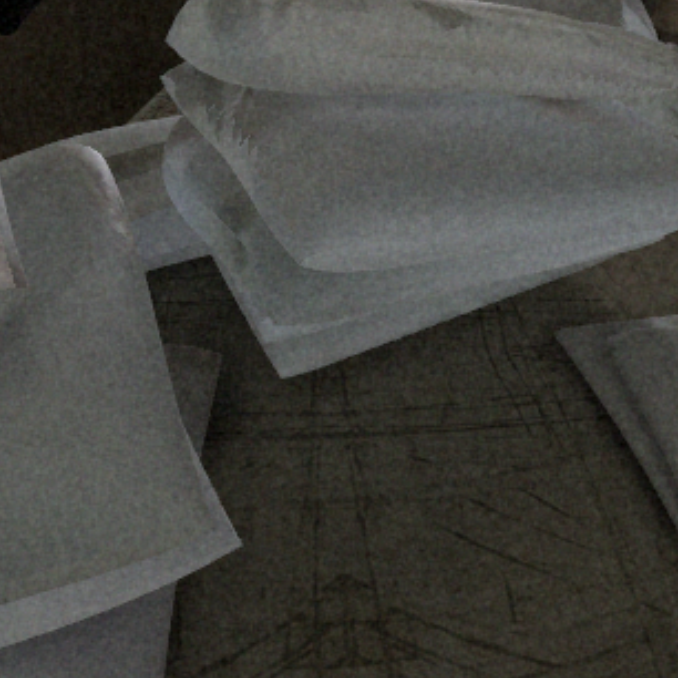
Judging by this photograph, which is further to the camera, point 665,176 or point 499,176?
point 665,176

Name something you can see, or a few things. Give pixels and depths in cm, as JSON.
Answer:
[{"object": "flat folded sheets", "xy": [628, 419], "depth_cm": 28.8}]

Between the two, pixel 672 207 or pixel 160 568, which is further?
pixel 672 207

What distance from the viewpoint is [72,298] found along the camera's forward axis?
0.139 metres

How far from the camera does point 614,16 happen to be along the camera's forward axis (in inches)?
29.59

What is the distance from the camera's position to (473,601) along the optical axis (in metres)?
0.223

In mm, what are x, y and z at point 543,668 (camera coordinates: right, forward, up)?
(104, 192, -174)

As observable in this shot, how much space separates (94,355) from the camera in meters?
0.126

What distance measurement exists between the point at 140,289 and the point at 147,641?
15.2 centimetres

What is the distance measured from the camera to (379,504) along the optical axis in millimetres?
267

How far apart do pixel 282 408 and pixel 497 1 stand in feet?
3.608

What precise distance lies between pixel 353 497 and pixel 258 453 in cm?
6.6

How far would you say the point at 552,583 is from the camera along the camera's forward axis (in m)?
0.227

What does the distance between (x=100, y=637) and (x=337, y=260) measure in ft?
0.613

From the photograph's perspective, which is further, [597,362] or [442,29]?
[597,362]

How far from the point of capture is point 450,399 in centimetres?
32.6

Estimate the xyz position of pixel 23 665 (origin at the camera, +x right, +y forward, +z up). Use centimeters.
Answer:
(-14.7, 14.6, -14.3)

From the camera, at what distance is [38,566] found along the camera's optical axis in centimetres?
10.1
